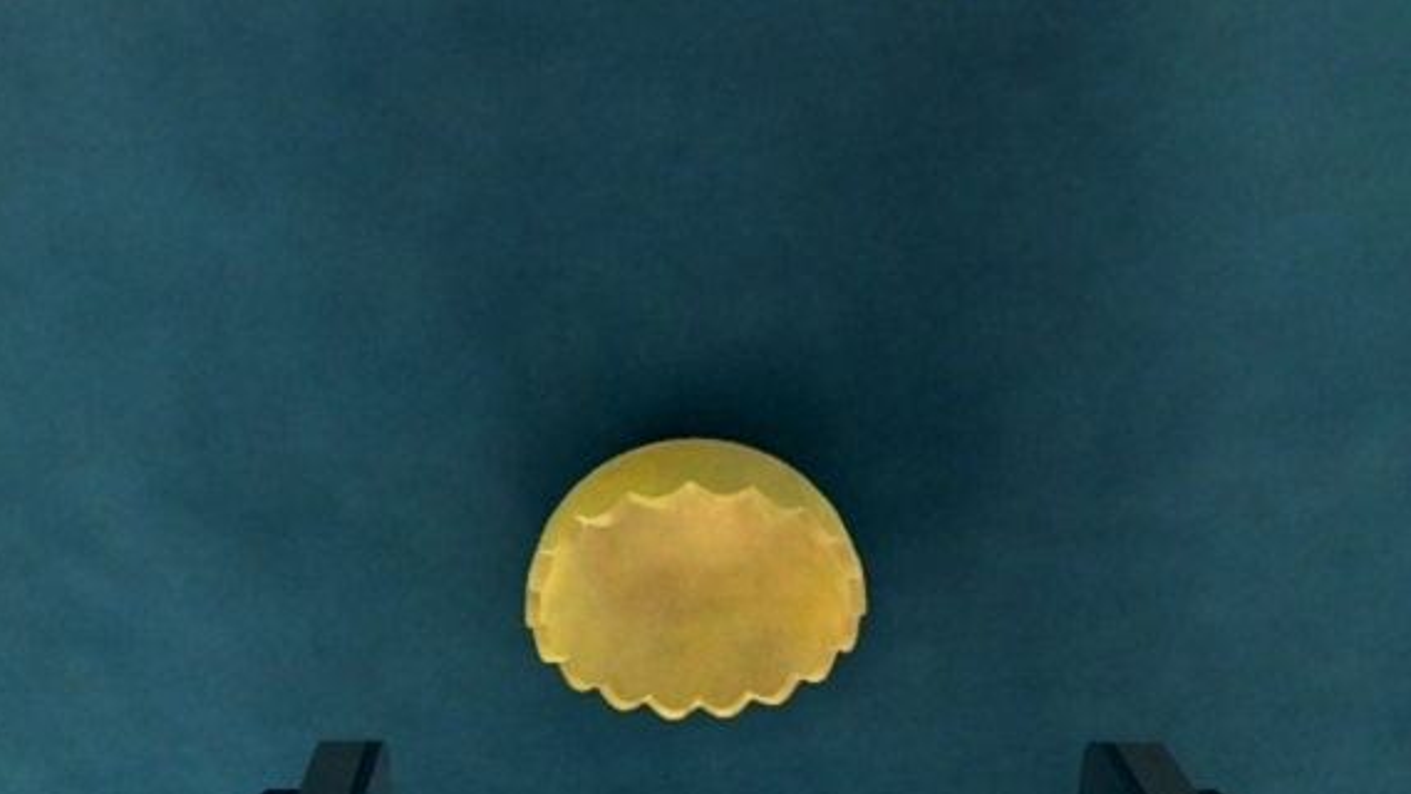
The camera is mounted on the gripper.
Question: To pick up the yellow round shell, how wide is it across? In metres, please. Format: JSON
Answer: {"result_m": 0.046}

